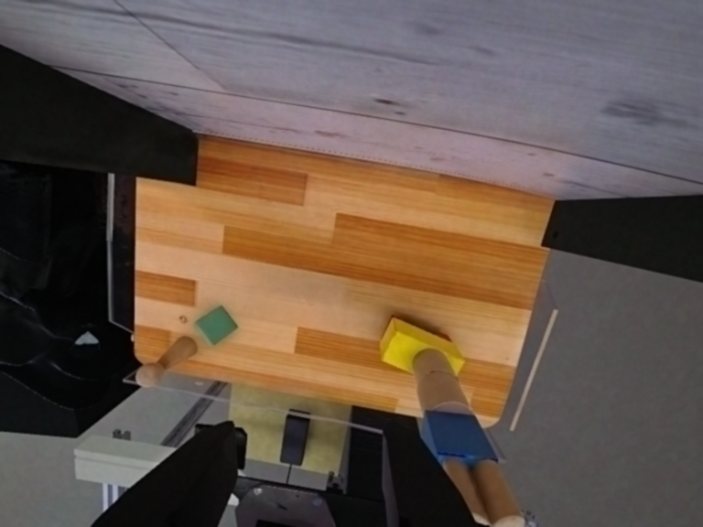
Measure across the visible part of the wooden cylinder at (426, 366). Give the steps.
True size ≈ 3.0 cm
Edges: (412, 366), (452, 367)
Apparent size = √((452 − 412)² + (367 − 366)²) = 40 px
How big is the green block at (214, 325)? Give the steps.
True size ≈ 3.3 cm
Edges: (201, 336), (228, 315)
Apparent size = √((228 − 201)² + (336 − 315)²) = 34 px
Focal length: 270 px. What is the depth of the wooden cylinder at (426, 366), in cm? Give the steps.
Distance from the camera = focal length × true size / apparent size = 270 × 3.0 / 40 = 20.2 cm
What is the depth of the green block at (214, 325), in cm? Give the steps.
Distance from the camera = focal length × true size / apparent size = 270 × 3.3 / 34 = 26.2 cm
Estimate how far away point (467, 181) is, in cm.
24.4
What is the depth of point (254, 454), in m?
0.764
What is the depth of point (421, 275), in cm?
26.3
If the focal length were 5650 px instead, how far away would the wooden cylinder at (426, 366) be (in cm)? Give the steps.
Distance from the camera = focal length × true size / apparent size = 5650 × 3.0 / 40 = 423.8 cm
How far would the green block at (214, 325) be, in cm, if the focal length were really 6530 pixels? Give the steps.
Distance from the camera = focal length × true size / apparent size = 6530 × 3.3 / 34 = 633.8 cm
